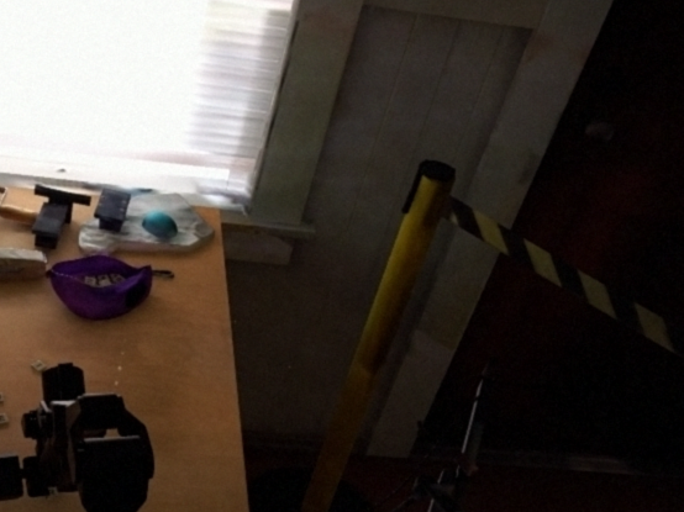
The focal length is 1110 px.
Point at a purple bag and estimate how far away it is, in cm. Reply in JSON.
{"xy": [96, 301], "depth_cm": 191.7}
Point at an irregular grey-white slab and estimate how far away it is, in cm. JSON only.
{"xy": [137, 238], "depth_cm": 207.3}
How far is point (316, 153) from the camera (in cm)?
218.0
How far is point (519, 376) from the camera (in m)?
2.711
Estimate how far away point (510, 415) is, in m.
2.793
